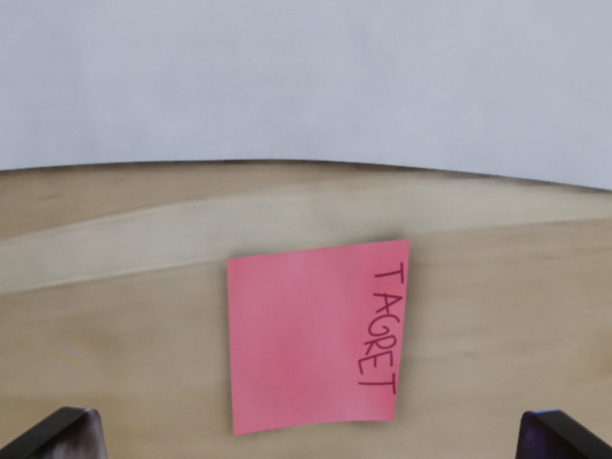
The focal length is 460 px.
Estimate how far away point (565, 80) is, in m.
0.172
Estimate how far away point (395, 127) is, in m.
0.177
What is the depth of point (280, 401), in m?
0.195
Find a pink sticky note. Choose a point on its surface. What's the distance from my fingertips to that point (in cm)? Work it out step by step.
Where the fingertips would meet: pixel (310, 437), depth ≈ 9.3 cm
Pink sticky note: pixel (344, 342), depth ≈ 19.1 cm
Forward = object depth - fingertip depth = 19.1 - 9.3 = 9.8 cm
Right of the fingertips ≈ 1.2 cm
Down from the fingertips ≈ -1.0 cm
Distance = sqrt(forward^2 + right^2 + down^2) = sqrt(9.8^2 + 1.2^2 + (-1.0)^2) = 9.9 cm
